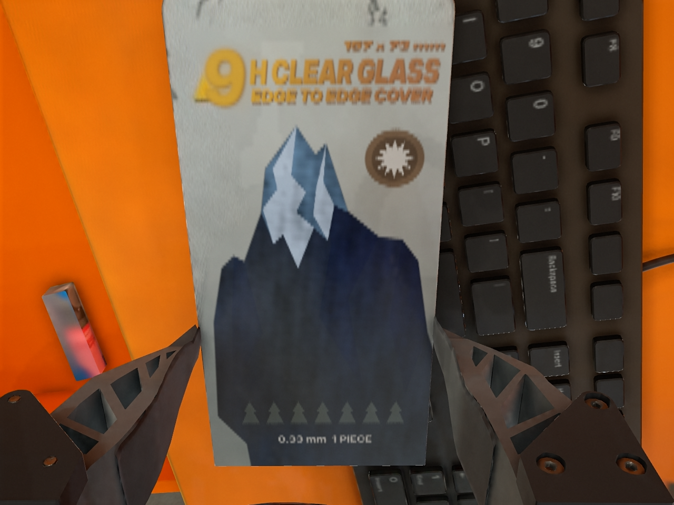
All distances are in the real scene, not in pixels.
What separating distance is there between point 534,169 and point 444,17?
0.073 metres

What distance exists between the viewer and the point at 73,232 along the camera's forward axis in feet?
1.336

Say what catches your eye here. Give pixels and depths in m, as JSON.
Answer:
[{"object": "small elongated container", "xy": [90, 361], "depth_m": 0.438}, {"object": "screen protector package", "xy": [288, 216], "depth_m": 0.185}]

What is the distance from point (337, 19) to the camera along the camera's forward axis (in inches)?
6.36

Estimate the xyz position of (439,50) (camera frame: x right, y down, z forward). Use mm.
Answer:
(27, -52, 165)

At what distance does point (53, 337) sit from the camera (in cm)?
44.7

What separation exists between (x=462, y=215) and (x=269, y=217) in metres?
0.076

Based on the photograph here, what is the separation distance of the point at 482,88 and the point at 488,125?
1.4 centimetres

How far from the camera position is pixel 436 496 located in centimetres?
29.6

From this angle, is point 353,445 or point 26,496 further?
point 353,445

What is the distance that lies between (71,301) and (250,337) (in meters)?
0.261

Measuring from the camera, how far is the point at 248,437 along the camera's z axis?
0.219 meters

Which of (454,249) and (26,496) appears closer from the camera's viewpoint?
(26,496)

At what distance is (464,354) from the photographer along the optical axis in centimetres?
18.2

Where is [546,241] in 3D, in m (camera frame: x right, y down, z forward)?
(0.076, -0.004, 0.230)

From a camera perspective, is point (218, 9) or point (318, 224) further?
point (318, 224)

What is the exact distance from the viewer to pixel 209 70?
6.58 inches

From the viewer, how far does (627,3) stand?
0.190 m
